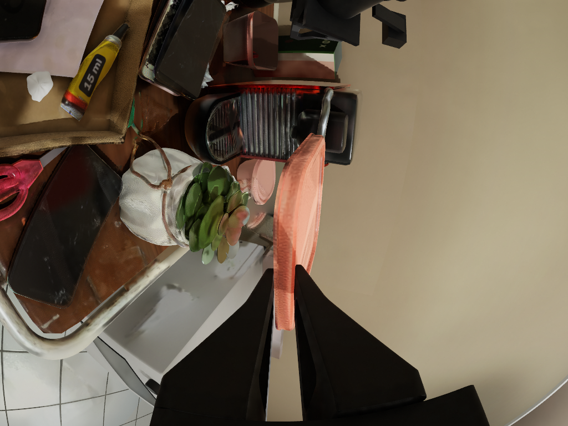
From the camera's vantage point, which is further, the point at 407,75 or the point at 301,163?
the point at 407,75

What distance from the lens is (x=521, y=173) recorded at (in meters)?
0.40

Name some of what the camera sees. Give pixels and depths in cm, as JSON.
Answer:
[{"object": "white plant pot", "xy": [180, 213], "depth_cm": 20.9}, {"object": "yellow glue tube", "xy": [106, 52], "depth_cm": 14.6}, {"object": "black phone", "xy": [86, 208], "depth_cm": 17.9}, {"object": "tub", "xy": [249, 35], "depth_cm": 29.3}]

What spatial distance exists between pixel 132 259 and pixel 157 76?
210mm

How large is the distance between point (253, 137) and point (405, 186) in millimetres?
382

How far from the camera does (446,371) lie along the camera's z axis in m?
0.71

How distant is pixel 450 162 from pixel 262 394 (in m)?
0.58

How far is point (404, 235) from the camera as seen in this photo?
58.0 cm

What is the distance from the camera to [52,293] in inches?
5.73

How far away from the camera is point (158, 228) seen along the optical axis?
22.5cm

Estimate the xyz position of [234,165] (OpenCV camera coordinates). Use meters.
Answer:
(-0.092, -0.090, 0.456)

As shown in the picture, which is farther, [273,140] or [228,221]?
[273,140]

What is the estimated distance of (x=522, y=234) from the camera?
0.45m

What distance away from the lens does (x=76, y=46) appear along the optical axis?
122 mm

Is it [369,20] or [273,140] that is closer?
[273,140]

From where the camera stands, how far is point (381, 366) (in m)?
0.04

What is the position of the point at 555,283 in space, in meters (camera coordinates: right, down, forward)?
(0.875, 0.228, 0.433)

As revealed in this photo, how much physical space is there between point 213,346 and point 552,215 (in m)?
0.82
